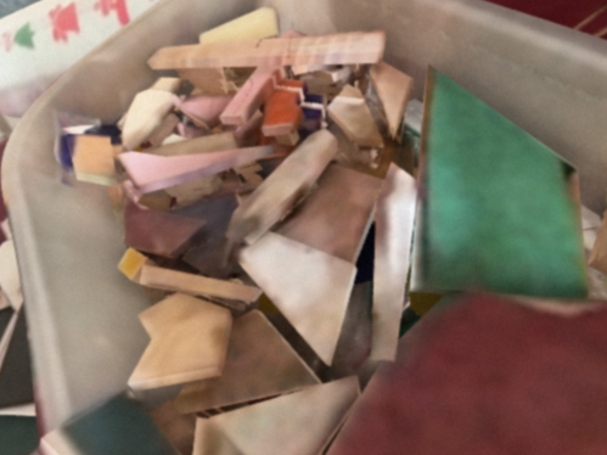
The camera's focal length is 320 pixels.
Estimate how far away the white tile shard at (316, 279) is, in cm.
11.2
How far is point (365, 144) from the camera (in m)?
0.139
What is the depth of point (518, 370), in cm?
7.4
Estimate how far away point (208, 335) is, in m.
0.105
